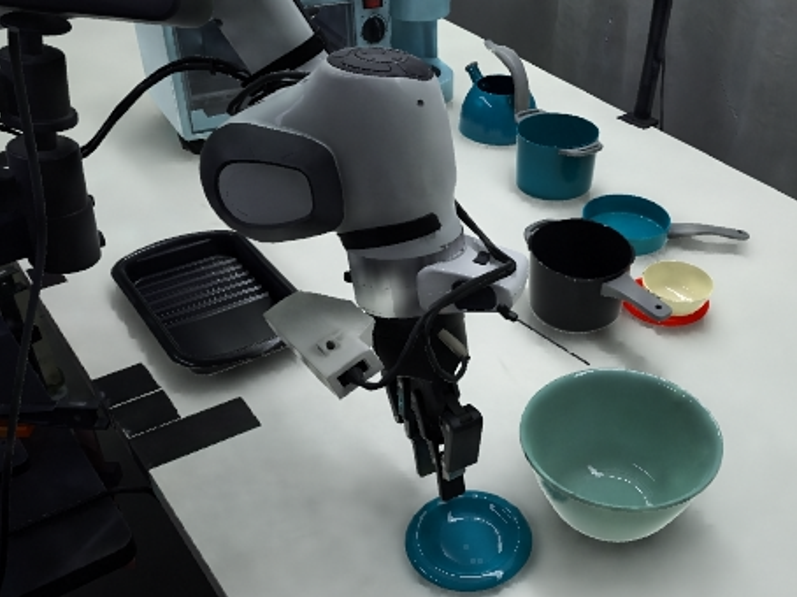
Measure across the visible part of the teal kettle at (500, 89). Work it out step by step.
Physical size ≈ 14.0 cm
Edges: (493, 145), (506, 47)
Size in the image = sqrt((506 - 493)^2 + (145 - 47)^2) = 99 px
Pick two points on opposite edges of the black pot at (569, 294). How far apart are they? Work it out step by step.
Physical size ≈ 12.6 cm
Edges: (593, 221), (602, 328)
Size in the image = sqrt((602 - 593)^2 + (328 - 221)^2) = 107 px
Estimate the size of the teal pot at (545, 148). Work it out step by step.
Physical size ≈ 10.7 cm
Edges: (516, 155), (596, 155)
Size in the image = 596 - 516 = 80 px
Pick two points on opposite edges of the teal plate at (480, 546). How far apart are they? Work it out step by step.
Physical size ≈ 10.4 cm
Edges: (405, 540), (531, 540)
Size in the image = 531 - 405 = 126 px
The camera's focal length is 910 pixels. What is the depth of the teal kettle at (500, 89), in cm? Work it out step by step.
Distance from the camera = focal length * physical size / size in the image = 910 * 14.0 / 99 = 128.7 cm
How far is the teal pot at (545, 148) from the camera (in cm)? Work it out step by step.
Distance from the camera = focal length * physical size / size in the image = 910 * 10.7 / 80 = 121.7 cm
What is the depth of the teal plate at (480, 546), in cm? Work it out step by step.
Distance from the camera = focal length * physical size / size in the image = 910 * 10.4 / 126 = 75.1 cm
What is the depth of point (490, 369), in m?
0.946
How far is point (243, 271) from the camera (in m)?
1.058
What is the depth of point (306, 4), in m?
1.245
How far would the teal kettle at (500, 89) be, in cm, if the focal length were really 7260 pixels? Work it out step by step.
Distance from the camera = focal length * physical size / size in the image = 7260 * 14.0 / 99 = 1026.7 cm
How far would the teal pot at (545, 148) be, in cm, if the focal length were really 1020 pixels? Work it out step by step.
Distance from the camera = focal length * physical size / size in the image = 1020 * 10.7 / 80 = 136.4 cm
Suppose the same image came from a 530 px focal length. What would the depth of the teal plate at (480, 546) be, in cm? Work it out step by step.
Distance from the camera = focal length * physical size / size in the image = 530 * 10.4 / 126 = 43.7 cm
